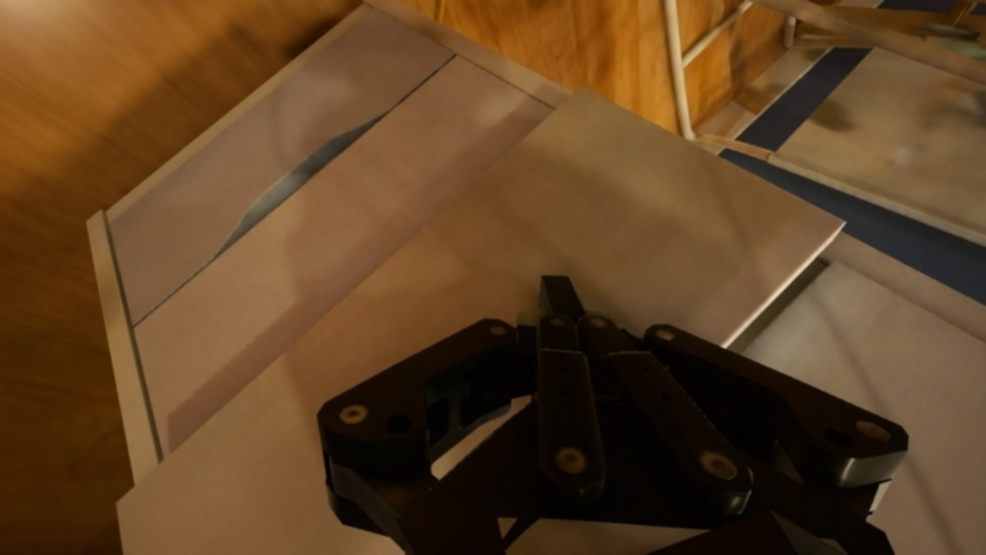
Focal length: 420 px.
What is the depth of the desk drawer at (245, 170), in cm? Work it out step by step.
Physical span ≈ 32.1 cm
Opposite edges: (121, 276), (413, 29)
Apparent span = √((413 − 121)² + (276 − 29)²) = 382 px
Distance from the camera = focal length × physical span / apparent span = 420 × 32.1 / 382 = 35.3 cm
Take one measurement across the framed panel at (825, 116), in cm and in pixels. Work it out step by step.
Physical span ≈ 28.1 cm
Opposite edges: (810, 179), (851, 16)
Apparent span = √((851 − 810)² + (179 − 16)²) = 168 px
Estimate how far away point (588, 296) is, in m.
0.178
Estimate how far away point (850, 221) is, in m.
0.902
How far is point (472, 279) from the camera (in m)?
0.199
